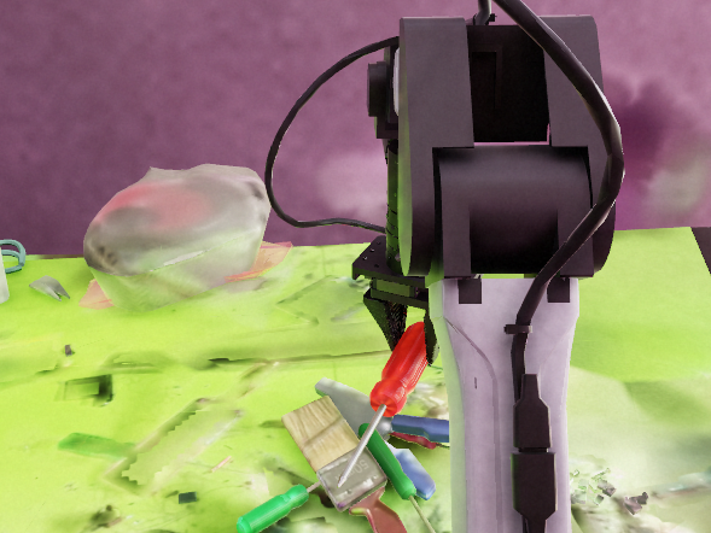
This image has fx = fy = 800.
[INFO] lens-to-green handled screwdriver at <383, 454> distance: 699 millimetres
[INFO] lens-to-red handled screwdriver at <413, 359> distance: 700 millimetres
[INFO] lens-to-pixel <613, 122> distance: 270 millimetres
[INFO] lens-to-bag at <167, 244> distance: 958 millimetres
[INFO] lens-to-paint brush at <321, 419> distance: 738 millimetres
[INFO] lens-to-pixel <214, 473> distance: 718 millimetres
[INFO] distant one of pixel <54, 269>, pixel <76, 521>: pixel <54, 269>
[INFO] the bag at <167, 244> → the paint brush at <321, 419> length: 339 millimetres
